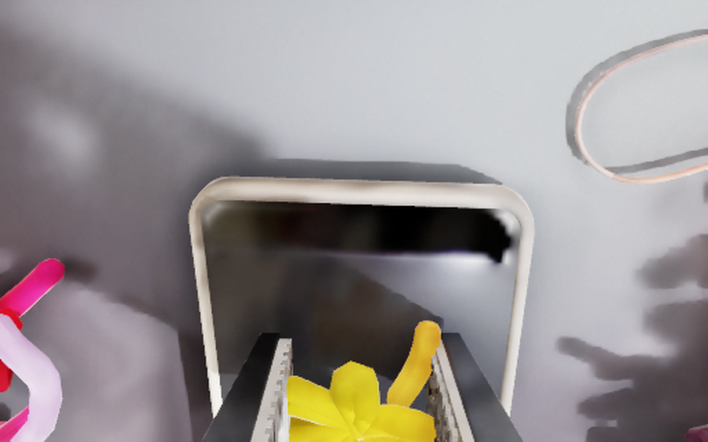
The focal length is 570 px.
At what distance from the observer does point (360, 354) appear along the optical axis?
5.89 inches

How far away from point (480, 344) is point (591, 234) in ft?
0.13

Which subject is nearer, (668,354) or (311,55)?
(311,55)

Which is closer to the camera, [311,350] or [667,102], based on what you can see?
[667,102]

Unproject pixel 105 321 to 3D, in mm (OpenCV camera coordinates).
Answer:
(-71, 29, 165)

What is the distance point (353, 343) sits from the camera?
5.85 inches

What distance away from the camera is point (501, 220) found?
0.433 ft

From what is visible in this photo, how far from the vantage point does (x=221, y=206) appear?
136 millimetres

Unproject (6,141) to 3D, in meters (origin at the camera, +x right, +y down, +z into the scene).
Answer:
(-0.088, -0.020, 0.145)

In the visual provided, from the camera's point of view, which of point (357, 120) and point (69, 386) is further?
point (69, 386)

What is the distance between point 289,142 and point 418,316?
54 millimetres

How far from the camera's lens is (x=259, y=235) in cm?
13.8

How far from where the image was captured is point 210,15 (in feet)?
0.42

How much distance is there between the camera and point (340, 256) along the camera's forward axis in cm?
13.9

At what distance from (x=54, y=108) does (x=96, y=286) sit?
1.97 inches

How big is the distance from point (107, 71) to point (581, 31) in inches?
4.28

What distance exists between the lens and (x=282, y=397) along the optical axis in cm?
12.1

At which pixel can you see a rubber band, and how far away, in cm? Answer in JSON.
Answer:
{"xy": [607, 174], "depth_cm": 13.2}
